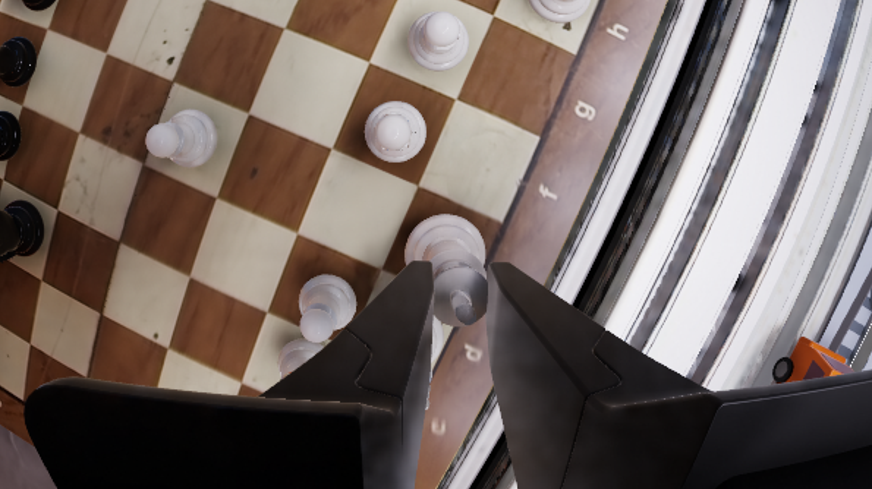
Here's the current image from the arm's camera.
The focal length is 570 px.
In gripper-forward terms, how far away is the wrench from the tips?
1.6 inches along the approach axis.
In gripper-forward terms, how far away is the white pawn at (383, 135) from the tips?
1.1 inches along the approach axis.
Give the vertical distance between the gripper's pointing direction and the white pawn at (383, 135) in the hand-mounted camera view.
0.9 inches up in the tool frame.
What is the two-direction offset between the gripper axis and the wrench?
The move is 6.8 inches right and 2.3 inches down.
